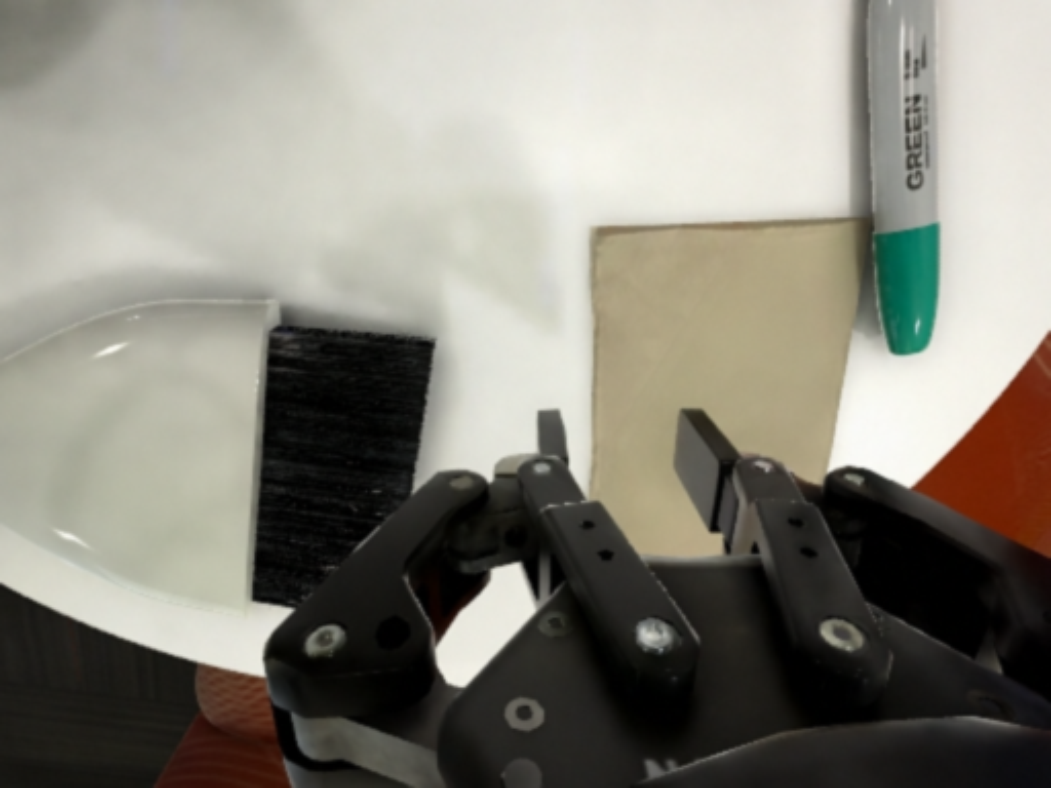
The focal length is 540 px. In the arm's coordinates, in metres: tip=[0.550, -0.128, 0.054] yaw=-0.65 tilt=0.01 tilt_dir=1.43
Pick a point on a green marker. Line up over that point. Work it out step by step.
Green marker: at (902, 101)
Spot straight below the gripper: (593, 378)
Gap right in the picture ≈ 0.099 m
Gap up in the picture ≈ 0.103 m
Picture right, in the arm's axes = (cos(yaw), sin(yaw)) = (cos(-0.65), sin(-0.65)) = (0.796, -0.605)
Picture up, in the arm's axes = (-sin(yaw), cos(yaw)) = (0.605, 0.796)
Move = gap right × picture right + gap up × picture up = 0.099 × (0.796, -0.605) + 0.103 × (0.605, 0.796) = (0.141, 0.022) m
New position = tip + move = (0.550, -0.128) + (0.141, 0.022) = (0.691, -0.106) m
Distance to move = √(0.141² + 0.022²) = 0.143 m
Lined up before moving (within 0.02 m)? 0.143 ≥ 0.02, so no
